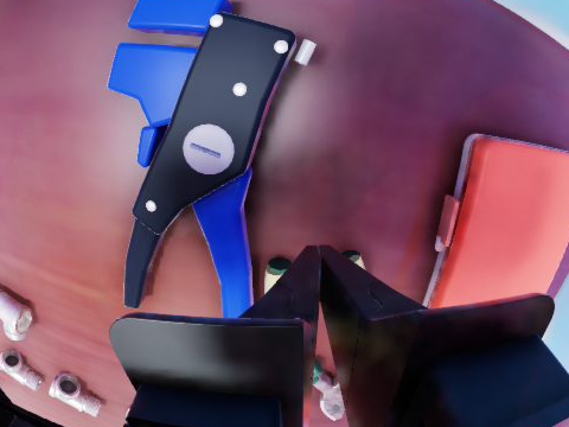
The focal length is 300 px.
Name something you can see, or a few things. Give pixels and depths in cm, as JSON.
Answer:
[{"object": "blue black wire stripper", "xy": [242, 56], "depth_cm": 9.9}, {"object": "silver pipe fitting", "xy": [88, 403], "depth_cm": 21.3}, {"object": "red-orange case", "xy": [498, 249], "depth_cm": 12.7}]

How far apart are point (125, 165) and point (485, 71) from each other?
0.185 meters

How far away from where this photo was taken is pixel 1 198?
0.146 meters

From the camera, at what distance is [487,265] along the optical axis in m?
0.131

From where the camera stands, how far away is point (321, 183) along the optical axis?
13.9 centimetres

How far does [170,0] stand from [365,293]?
12.2cm

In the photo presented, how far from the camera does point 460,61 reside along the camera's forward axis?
0.113m

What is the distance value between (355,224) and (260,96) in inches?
3.05

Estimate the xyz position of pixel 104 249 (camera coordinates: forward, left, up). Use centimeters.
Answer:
(15.7, 10.6, -2.1)

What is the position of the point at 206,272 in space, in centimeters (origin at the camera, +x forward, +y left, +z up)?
(16.0, 4.2, -3.2)

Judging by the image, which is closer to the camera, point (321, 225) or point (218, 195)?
point (218, 195)

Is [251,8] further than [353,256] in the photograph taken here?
No

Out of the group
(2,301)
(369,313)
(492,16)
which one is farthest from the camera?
(2,301)

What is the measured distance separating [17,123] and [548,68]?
307mm

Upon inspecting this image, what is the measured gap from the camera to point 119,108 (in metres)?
0.126

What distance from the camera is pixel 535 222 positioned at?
121mm

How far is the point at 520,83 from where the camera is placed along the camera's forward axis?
113 millimetres

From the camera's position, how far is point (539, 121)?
0.394 ft
